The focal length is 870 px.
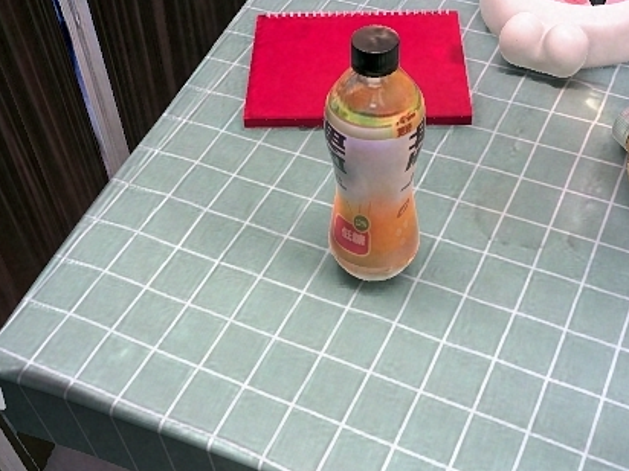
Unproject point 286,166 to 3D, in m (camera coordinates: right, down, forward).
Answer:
(-0.025, -0.061, 0.769)

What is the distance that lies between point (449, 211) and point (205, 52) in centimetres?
92.5

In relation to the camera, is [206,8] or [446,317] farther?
[206,8]

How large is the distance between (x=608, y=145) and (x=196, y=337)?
40.0 centimetres

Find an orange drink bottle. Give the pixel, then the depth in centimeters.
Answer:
(367, 112), 54.6 centimeters

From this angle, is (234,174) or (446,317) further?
(234,174)

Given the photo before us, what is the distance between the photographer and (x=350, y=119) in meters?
0.551

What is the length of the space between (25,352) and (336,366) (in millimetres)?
231

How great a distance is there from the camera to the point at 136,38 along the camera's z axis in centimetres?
139.3

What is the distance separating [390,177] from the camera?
1.903ft

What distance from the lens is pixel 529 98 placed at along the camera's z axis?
2.672 ft

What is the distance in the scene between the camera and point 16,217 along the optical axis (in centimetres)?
119.3

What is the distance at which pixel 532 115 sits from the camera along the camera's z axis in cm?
79.8

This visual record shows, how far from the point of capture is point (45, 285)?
68.5 centimetres

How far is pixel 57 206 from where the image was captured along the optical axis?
4.276 ft

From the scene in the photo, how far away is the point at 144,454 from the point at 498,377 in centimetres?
26.6

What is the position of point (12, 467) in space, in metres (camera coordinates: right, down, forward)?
(-0.439, 0.338, 1.256)

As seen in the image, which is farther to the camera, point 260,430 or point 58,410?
point 58,410
